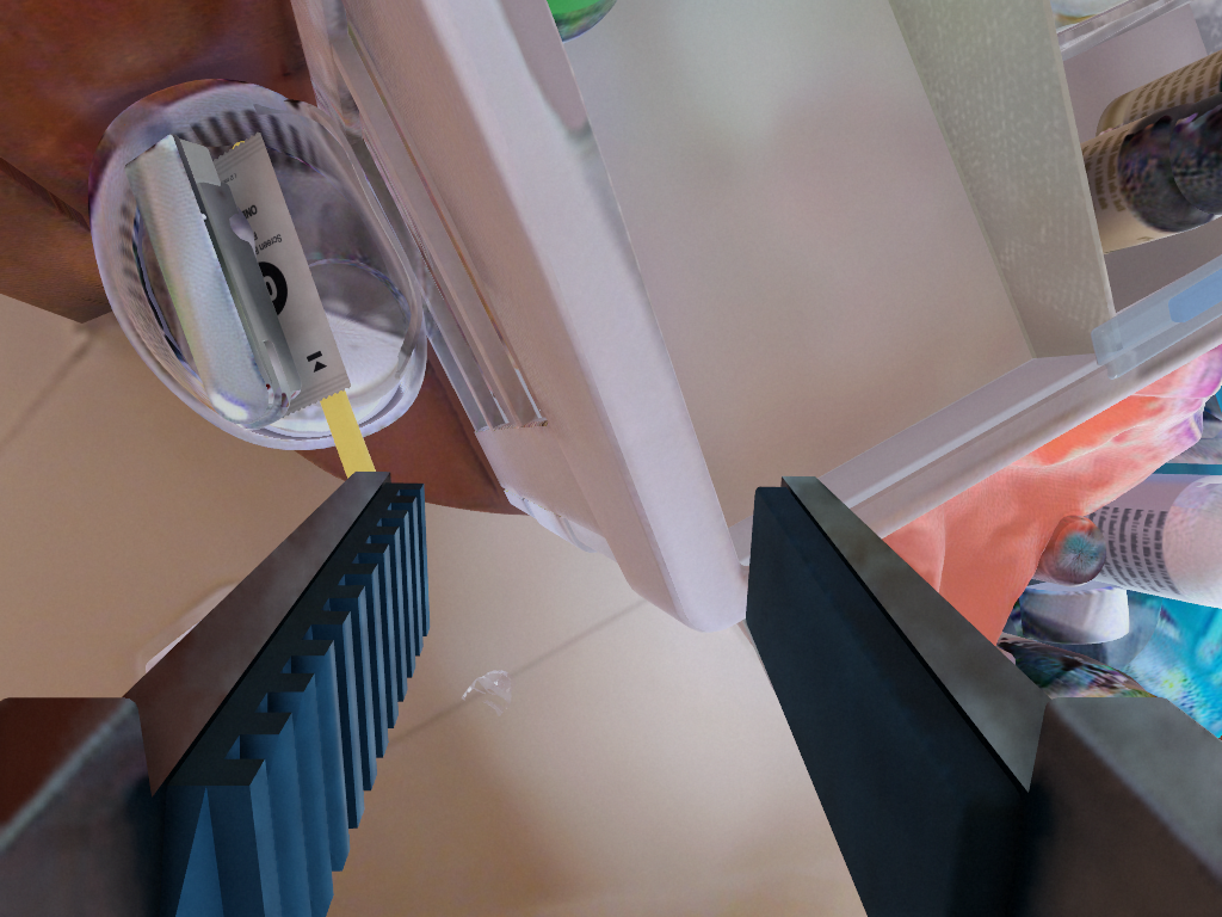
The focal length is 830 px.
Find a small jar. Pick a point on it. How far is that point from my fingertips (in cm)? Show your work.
Where the fingertips would meet: at (586, 552), depth: about 8.7 cm
Small jar: at (1069, 559), depth: about 30.5 cm
Forward = object depth - fingertip depth = 30.5 - 8.7 = 21.8 cm
Right of the fingertips: about 17.1 cm
Down from the fingertips: about 2.7 cm
Total distance = sqrt(forward^2 + right^2 + down^2) = sqrt(21.8^2 + 17.1^2 + 2.7^2) = 27.8 cm
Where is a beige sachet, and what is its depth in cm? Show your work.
Pixel: (264, 205)
Edges: (227, 152), (317, 402)
Span in pixels = sqrt((317 - 227)^2 + (402 - 152)^2) = 266 px
Actual span: about 9.5 cm
Depth = focal length * actual span / span in pixels = 830 * 9.5 / 266 = 29.6 cm
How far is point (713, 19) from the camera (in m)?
0.168
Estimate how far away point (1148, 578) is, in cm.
32.6
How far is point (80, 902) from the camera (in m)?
0.032
